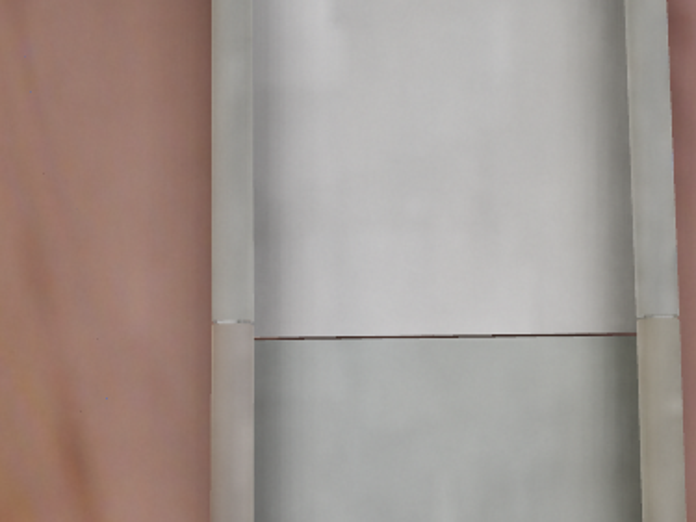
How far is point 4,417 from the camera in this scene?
0.188 metres

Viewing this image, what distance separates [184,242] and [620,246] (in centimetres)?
5.8

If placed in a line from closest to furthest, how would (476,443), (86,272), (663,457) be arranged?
(663,457), (476,443), (86,272)

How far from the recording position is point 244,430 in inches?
5.90

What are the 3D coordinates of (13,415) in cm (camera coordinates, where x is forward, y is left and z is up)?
(18.8, 4.4, -2.0)

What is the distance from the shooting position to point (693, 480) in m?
0.183

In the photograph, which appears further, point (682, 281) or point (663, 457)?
point (682, 281)

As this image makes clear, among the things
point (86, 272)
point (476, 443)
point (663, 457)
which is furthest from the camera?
point (86, 272)

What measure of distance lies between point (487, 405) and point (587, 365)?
13 mm

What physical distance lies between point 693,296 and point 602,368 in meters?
0.024

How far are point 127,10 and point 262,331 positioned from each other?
0.051 m

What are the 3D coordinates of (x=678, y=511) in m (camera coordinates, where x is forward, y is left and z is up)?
(0.146, -0.034, -0.026)

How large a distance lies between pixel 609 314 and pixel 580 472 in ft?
0.063

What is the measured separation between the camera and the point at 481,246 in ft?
0.560

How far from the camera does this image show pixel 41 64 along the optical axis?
0.628 ft

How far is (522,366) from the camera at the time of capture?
168mm

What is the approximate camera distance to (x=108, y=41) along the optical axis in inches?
7.53

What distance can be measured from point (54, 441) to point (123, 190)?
3.4 centimetres

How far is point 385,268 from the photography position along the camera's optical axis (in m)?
0.171

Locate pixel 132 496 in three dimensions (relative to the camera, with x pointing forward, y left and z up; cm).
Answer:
(18.6, 2.8, -3.1)

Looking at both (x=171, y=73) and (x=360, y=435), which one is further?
(x=171, y=73)

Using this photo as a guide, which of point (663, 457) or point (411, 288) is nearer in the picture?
point (663, 457)

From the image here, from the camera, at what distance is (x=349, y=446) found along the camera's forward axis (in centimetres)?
16.8
